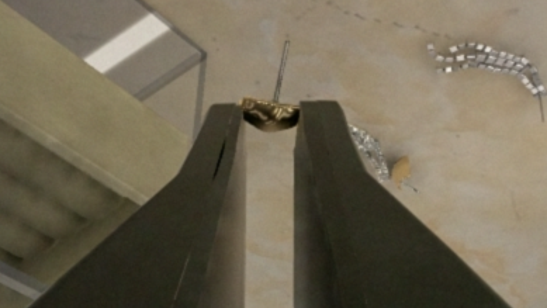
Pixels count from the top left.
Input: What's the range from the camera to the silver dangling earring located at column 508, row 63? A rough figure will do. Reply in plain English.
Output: 24 cm from the camera.
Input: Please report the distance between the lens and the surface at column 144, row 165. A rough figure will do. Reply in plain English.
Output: Depth: 20 cm.
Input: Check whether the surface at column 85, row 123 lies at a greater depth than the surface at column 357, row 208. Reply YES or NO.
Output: YES
